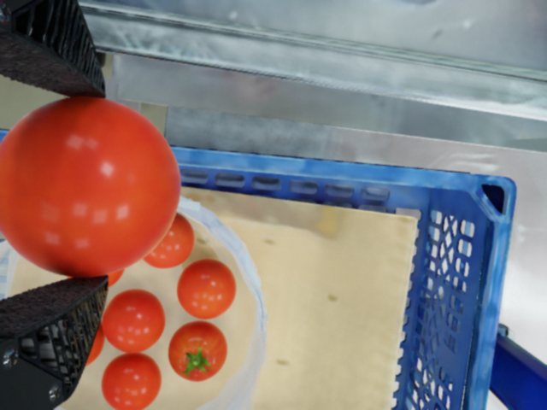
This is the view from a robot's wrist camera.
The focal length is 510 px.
1. Looking at the gripper, is the blue crate located at (486,191) off to its left or its right?
Right, judging by the image.
2. Up or down, and how much, to bring the fingers in line with the blue crate located at (486,191) in the wrist camera picture?
3 mm down in the tool frame.
3. How far should I advance the hand so its fingertips are level with the blue crate located at (486,191)?
230 mm ahead.
